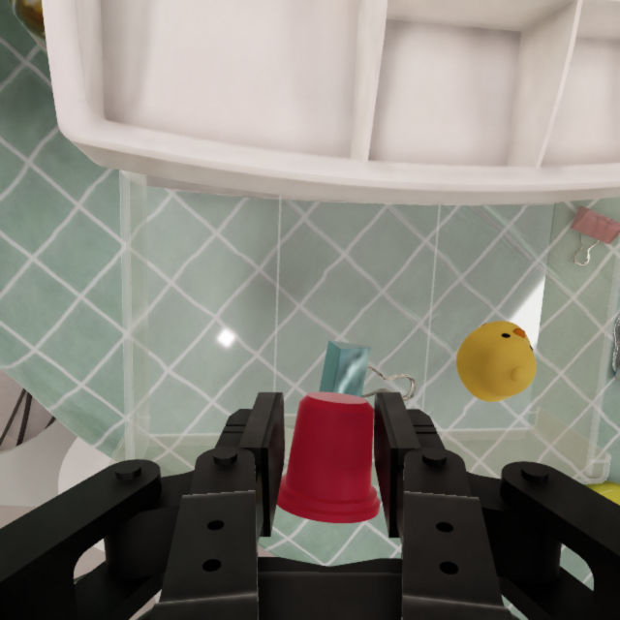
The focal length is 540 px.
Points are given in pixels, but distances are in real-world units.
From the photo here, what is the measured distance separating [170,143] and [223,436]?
0.087 meters

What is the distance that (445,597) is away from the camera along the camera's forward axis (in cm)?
6.7

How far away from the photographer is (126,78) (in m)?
0.175

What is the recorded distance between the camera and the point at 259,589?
7.7 cm

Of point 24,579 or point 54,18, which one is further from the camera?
point 54,18

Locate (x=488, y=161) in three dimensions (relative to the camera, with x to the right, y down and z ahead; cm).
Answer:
(6.4, -5.4, 19.6)

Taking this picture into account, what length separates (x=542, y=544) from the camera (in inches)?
3.96

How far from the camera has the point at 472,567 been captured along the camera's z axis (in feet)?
0.236

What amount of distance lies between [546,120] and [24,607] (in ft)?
0.598

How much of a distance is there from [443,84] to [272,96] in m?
0.059

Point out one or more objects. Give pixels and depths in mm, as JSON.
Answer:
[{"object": "yellow round toy", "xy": [482, 357], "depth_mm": 251}, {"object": "red tapered cylinder", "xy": [321, 451], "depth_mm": 147}]

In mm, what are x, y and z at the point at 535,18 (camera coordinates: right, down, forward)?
(73, -94, 176)

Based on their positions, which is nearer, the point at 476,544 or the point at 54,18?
the point at 476,544

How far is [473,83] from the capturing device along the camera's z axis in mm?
190

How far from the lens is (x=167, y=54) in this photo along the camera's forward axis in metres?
0.175

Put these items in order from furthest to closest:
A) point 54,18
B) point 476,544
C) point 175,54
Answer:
point 175,54 → point 54,18 → point 476,544

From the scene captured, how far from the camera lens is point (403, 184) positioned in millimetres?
174

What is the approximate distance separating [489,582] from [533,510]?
1.28 inches
